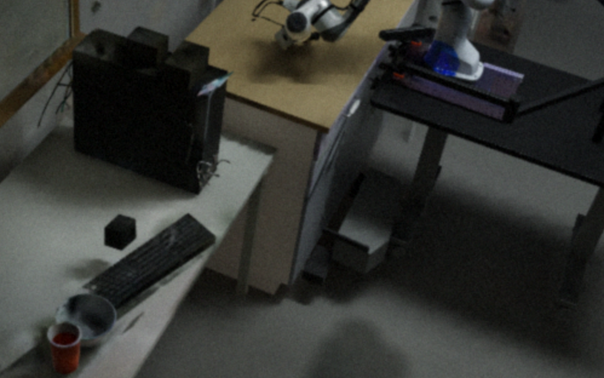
| farther object (the cup at 70,333 | the computer at 126,119) | The computer. |
| the keyboard at 190,241 distance from the cup at 70,333 | 0.53 m. |
| point-to-point distance point 373,52–the computer at 126,119 | 1.04 m. |
| the keyboard at 190,241 distance to camera | 2.81 m. |
